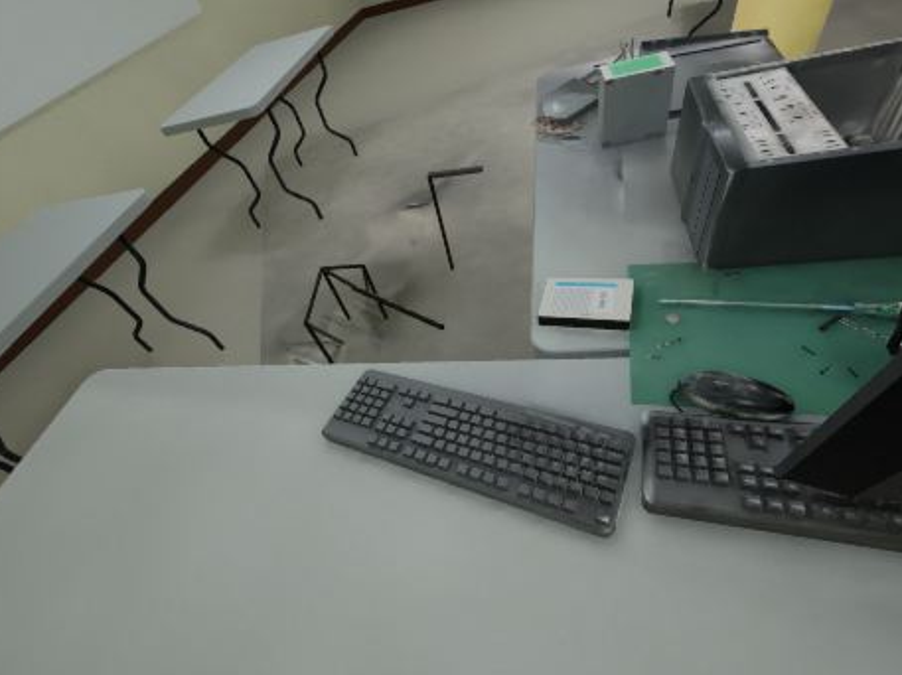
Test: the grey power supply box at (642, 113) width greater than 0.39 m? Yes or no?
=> No.
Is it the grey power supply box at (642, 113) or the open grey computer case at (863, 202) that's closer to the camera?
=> The open grey computer case.
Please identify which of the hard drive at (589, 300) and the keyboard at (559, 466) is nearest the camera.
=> The keyboard.
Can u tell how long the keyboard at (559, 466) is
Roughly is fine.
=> 0.44 m.
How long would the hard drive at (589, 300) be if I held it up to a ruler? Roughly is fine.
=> 0.15 m.
